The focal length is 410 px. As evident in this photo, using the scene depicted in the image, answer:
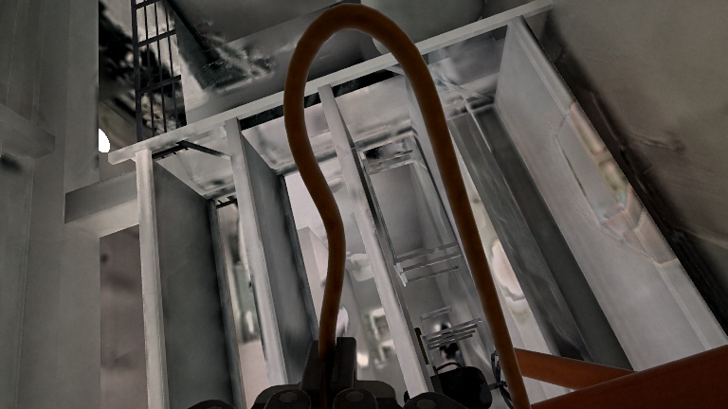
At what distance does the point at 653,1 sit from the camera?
3.970 feet

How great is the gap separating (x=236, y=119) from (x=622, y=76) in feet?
4.918

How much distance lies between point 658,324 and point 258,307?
136.3 cm

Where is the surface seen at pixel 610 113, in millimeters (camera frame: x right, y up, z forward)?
(949, 351, 1592)

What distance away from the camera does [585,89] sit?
67.30 inches

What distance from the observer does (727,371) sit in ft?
0.659

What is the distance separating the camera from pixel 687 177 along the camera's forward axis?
131.0 centimetres

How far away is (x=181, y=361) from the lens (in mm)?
1608

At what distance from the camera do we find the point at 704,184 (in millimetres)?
1250

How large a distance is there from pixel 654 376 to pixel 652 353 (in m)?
1.630

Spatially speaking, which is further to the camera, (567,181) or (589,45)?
(567,181)

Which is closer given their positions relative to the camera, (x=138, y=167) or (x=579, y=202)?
(x=579, y=202)

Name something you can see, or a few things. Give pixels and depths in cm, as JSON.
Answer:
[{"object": "brown clothes hanger", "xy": [495, 319], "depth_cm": 13.6}, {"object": "white metal shelves", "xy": [196, 331], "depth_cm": 178.2}]

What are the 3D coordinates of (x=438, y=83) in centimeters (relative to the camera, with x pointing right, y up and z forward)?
(36.1, 58.6, 201.0)

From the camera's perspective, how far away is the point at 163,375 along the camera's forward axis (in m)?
1.426

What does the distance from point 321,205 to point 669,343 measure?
5.483 feet

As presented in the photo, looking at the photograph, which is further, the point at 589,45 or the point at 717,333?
the point at 589,45

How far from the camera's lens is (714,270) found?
1.332 metres
